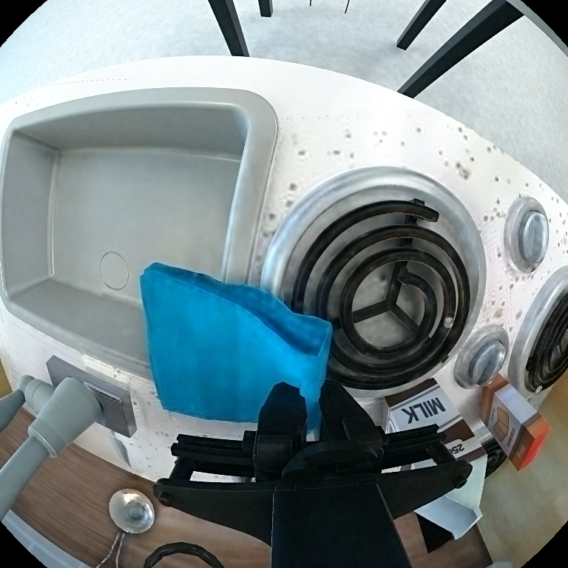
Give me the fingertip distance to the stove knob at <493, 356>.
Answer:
The distance separating the stove knob at <493, 356> from the fingertips is 0.134 meters.
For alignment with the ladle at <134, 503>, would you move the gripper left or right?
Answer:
The ladle at <134, 503> is positioned to the gripper's left.
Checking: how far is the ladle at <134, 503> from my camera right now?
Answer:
The estimated depth of the ladle at <134, 503> from the camera is 0.159 meters.
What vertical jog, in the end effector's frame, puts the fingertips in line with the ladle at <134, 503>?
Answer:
Seen from the wrist camera, the ladle at <134, 503> sits off the gripper axis vertically, at 0.170 meters down.
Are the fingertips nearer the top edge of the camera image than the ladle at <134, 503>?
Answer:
Yes.
